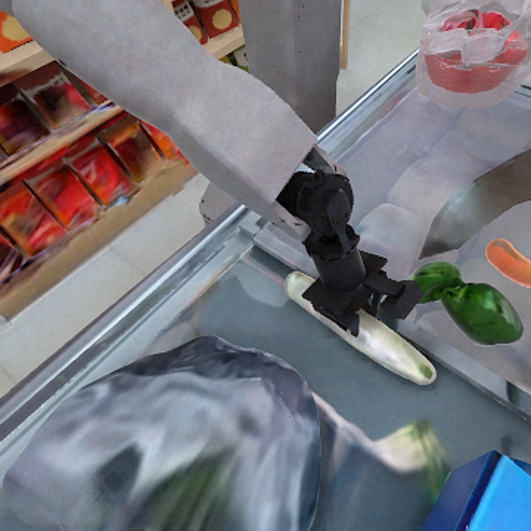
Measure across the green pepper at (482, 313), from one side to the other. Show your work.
Actual size ≈ 7.4 cm
Opposite edges: (463, 333), (502, 293)
Apparent size = √((502 - 463)² + (333 - 293)²) = 56 px
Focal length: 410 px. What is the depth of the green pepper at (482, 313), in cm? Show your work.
Distance = focal length × actual size / apparent size = 410 × 7.4 / 56 = 54.2 cm
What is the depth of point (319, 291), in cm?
52.3
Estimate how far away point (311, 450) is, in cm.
46.5
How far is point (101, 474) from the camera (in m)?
0.447
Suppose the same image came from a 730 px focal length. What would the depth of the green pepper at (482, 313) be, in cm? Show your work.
Distance = focal length × actual size / apparent size = 730 × 7.4 / 56 = 96.5 cm
